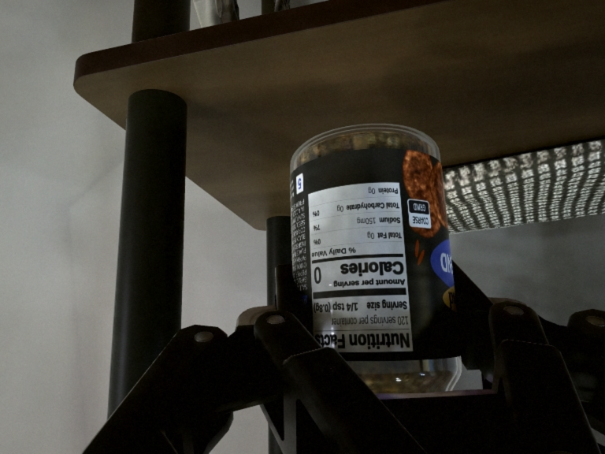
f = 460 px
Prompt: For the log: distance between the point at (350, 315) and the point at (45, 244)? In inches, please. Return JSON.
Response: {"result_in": 25.9}

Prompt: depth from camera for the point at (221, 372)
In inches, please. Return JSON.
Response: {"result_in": 4.4}

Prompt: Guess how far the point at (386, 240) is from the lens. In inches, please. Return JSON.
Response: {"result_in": 5.2}

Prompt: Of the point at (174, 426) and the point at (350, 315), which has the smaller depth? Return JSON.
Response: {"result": "point at (174, 426)"}

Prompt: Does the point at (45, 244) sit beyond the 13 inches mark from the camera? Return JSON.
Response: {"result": true}

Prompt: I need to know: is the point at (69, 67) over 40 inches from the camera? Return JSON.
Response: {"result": false}

